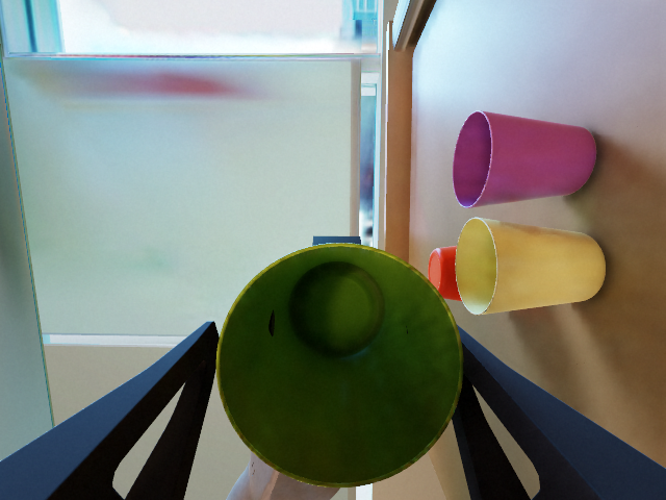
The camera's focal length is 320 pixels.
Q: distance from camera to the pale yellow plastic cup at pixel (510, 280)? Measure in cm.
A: about 22.1 centimetres
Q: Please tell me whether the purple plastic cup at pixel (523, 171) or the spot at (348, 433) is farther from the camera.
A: the purple plastic cup at pixel (523, 171)
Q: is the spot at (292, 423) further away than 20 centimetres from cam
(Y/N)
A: N
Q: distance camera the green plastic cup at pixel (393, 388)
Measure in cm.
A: about 13.8 centimetres
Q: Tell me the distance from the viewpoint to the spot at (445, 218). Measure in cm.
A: about 57.4 centimetres
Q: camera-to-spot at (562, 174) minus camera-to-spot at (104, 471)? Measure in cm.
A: about 17.2 centimetres
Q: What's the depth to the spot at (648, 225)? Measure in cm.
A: about 20.1 centimetres
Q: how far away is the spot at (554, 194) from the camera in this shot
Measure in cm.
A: about 25.8 centimetres
